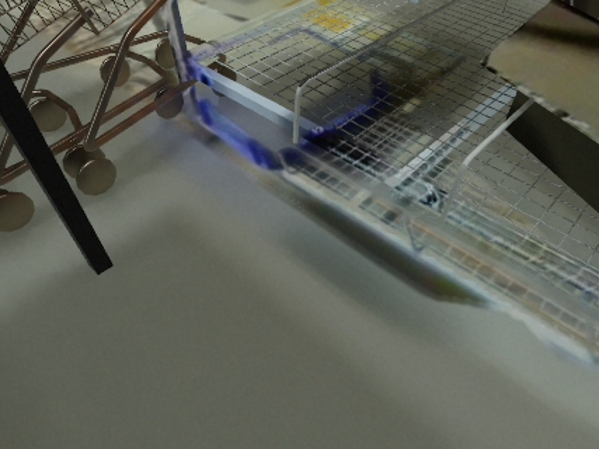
> Please report the distance between the lens and the wire mesh rack near (502, 9). Answer in m. Roughly is fine. Digits only.
1.30
> which is deeper the point at (90, 149) or the point at (589, 28)
point at (90, 149)
> does the point at (563, 27) sit closer to the lens than the point at (150, 13) does
Answer yes or no.
Yes
> So is the point at (4, 101) further from the camera than 1 m, would you say? Answer yes or no.
No
> depth of the point at (77, 152)
Answer in m. Roughly is fine. Digits only.
1.03
> What distance is the point at (65, 164) from the camera at in m? Roughly is fine. Digits only.
1.04
> Tell me how far it is between the wire mesh rack near (502, 9) and the point at (90, 149). Answer in m. Roughly is fine. Digits only.
1.24
